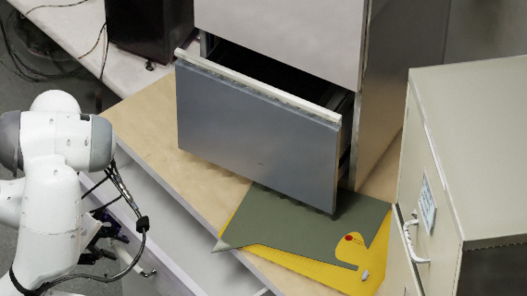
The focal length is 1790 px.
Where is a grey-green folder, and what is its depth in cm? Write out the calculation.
Position in the image: (283, 216)
Opposite edges: (233, 214), (376, 232)
Apparent size = sqrt((376 - 233)^2 + (232 - 214)^2) = 144 px
True size ≈ 30.6 cm
Distance = focal length * true size / apparent size = 1790 * 30.6 / 144 = 380.4 cm
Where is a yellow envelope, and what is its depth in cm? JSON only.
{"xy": [369, 282], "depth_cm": 369.8}
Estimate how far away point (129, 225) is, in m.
3.839
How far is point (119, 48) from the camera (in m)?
4.379
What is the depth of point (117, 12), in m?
4.285
